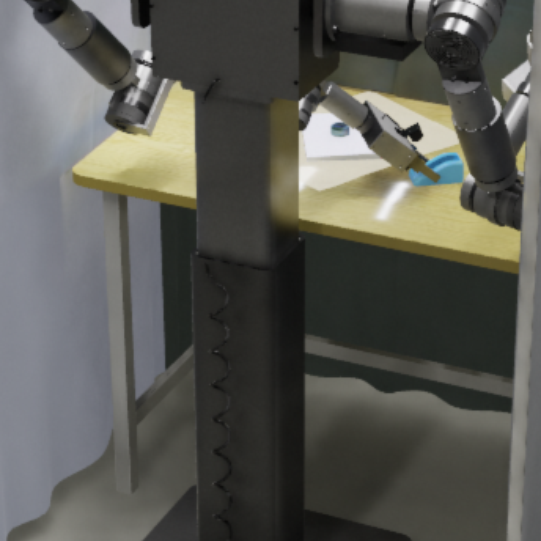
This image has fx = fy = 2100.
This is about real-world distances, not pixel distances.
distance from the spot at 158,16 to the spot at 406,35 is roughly 43 cm
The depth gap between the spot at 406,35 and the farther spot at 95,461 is 112 cm.
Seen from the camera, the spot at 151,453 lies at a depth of 448 cm.
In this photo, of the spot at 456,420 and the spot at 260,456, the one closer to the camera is the spot at 260,456.
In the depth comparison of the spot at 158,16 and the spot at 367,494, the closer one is the spot at 158,16.
